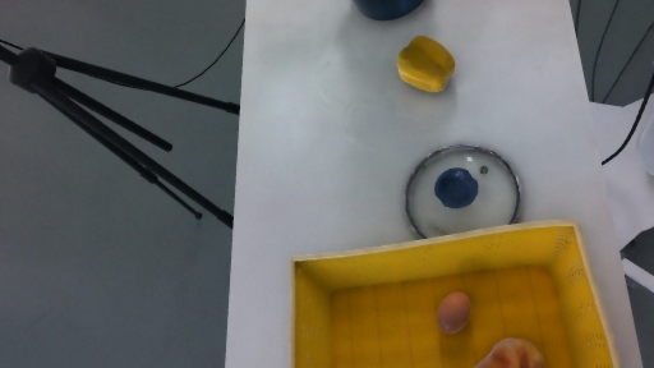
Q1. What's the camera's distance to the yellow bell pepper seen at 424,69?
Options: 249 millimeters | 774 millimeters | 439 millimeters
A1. 774 millimeters

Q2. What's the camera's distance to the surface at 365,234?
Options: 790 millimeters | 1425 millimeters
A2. 790 millimeters

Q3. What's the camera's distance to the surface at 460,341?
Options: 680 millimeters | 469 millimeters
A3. 680 millimeters

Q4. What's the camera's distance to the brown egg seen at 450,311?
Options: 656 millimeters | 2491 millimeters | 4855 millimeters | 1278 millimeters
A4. 656 millimeters

